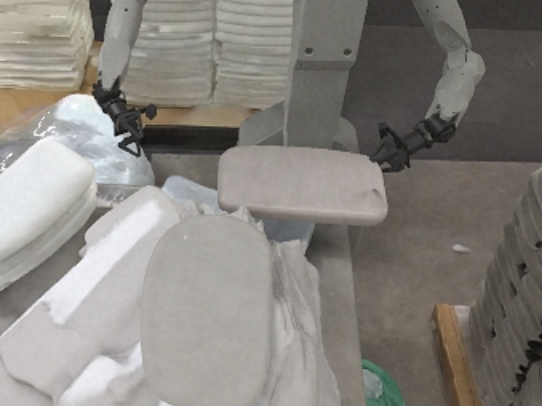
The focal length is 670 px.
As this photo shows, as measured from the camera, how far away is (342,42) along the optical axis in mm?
2123

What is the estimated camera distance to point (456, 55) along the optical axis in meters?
2.23

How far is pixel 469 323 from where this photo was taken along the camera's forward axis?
2.54 m

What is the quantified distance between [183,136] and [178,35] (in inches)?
20.41

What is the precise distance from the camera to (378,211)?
1.78 m

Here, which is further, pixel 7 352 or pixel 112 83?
pixel 112 83

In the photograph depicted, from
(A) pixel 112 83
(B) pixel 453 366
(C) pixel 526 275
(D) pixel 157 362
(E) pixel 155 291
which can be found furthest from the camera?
(B) pixel 453 366

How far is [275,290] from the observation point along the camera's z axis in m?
1.34

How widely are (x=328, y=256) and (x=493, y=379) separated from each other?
0.82 metres

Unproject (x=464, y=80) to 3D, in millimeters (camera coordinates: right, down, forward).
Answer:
(564, -362, 2083)

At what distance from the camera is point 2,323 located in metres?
1.62

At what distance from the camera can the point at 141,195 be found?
1490 millimetres

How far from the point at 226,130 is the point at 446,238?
1093 mm

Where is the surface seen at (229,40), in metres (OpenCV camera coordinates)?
(-0.189, -0.730, 3.028)

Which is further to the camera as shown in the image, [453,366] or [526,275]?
[453,366]

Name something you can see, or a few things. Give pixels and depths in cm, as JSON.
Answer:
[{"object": "cushion", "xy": [288, 194], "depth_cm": 176.5}, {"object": "stacked white insert", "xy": [13, 213], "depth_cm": 167.0}]

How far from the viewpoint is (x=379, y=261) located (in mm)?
2871

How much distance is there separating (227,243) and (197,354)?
10.66 inches
